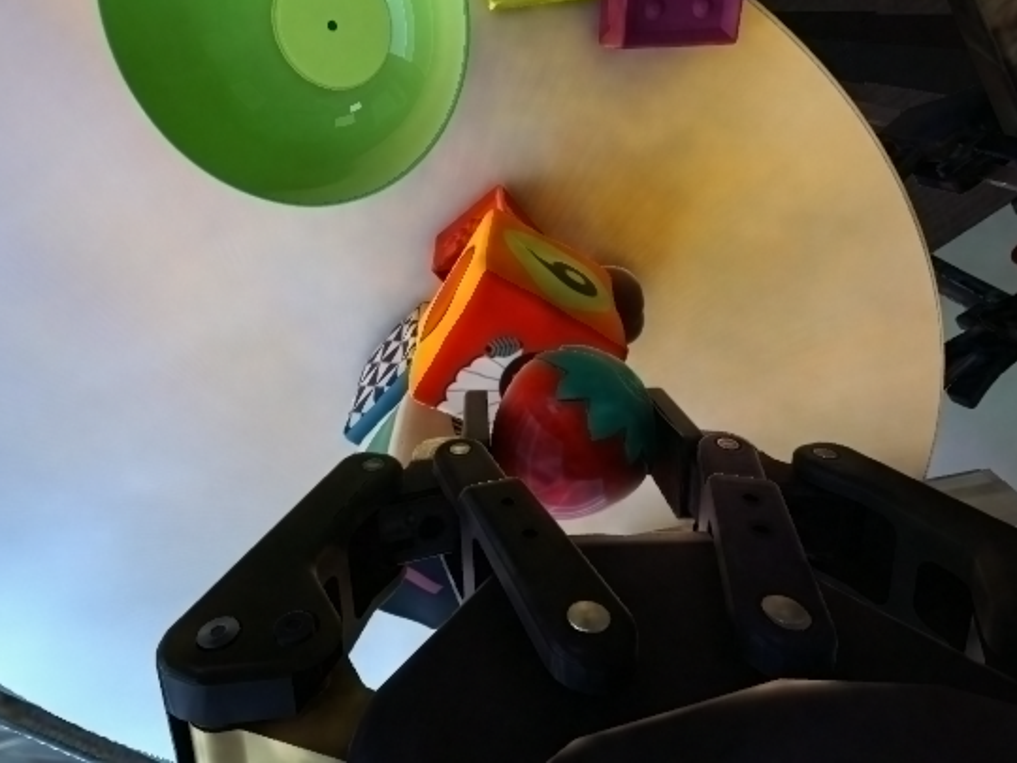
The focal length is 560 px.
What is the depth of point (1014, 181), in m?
0.389
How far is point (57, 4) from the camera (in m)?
0.302
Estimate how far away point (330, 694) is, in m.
0.076
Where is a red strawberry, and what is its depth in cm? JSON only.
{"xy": [582, 454], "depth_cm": 14.0}
